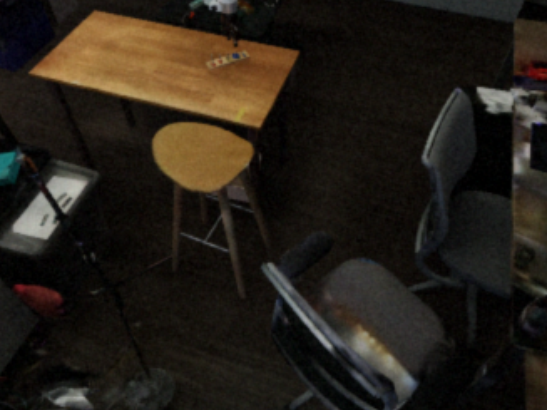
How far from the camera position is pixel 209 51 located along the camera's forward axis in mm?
2407

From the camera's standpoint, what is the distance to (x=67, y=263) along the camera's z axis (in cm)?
223.8

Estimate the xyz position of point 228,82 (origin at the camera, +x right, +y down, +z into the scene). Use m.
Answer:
(-0.212, -0.580, 2.247)

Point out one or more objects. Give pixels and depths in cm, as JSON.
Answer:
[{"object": "chair", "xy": [362, 320], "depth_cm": 169.0}, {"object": "stool", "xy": [203, 159], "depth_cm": 190.4}]

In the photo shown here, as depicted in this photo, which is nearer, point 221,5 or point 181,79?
point 221,5

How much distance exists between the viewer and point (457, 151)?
6.248 ft

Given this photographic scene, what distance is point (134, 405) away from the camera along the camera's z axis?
79.16 inches

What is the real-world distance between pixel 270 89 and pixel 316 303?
1.044 meters

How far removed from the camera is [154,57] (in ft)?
7.779

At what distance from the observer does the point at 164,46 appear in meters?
2.434

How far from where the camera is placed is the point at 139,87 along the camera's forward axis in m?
2.223

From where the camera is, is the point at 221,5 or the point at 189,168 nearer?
the point at 189,168

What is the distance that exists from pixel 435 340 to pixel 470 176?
3.875 feet

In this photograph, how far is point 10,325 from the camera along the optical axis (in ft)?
6.320

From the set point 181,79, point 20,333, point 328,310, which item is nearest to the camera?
point 328,310

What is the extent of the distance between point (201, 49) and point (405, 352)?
1745 millimetres

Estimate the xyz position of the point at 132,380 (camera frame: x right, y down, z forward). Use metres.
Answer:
(-0.635, 0.800, 2.094)

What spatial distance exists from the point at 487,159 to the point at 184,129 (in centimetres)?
152.5
